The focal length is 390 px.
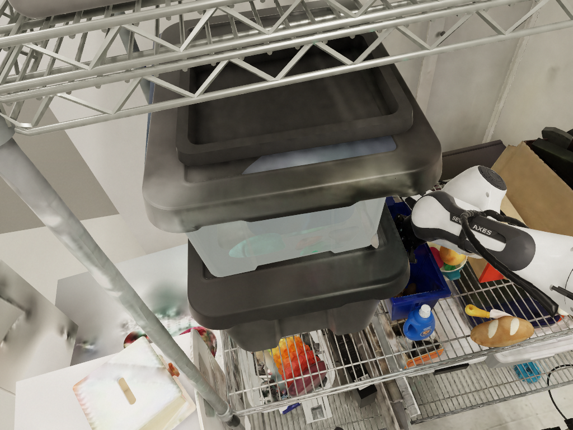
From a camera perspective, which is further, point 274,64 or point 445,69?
point 445,69

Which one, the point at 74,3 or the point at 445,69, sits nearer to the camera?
the point at 74,3

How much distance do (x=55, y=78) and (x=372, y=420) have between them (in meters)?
1.593

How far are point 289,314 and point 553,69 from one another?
4.786 ft

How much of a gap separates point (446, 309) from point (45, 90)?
144.4 cm

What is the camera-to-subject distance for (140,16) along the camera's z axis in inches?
9.45

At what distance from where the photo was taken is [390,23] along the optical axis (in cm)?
27.6

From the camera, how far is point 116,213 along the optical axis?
233.4 cm

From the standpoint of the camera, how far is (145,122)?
1.445 metres

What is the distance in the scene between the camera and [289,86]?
2.163 ft

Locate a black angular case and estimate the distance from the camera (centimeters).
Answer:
[563,160], 93.8 centimeters

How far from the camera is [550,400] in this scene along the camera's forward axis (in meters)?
1.490

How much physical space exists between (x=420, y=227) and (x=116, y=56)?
0.598m

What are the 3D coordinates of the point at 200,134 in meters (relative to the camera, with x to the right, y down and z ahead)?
(-0.131, -0.122, 0.599)

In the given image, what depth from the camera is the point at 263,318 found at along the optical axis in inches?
29.01

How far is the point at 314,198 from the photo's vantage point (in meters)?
0.525

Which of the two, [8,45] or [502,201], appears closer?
[8,45]

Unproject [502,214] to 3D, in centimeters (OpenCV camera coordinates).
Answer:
(47.6, -0.2, 86.9)
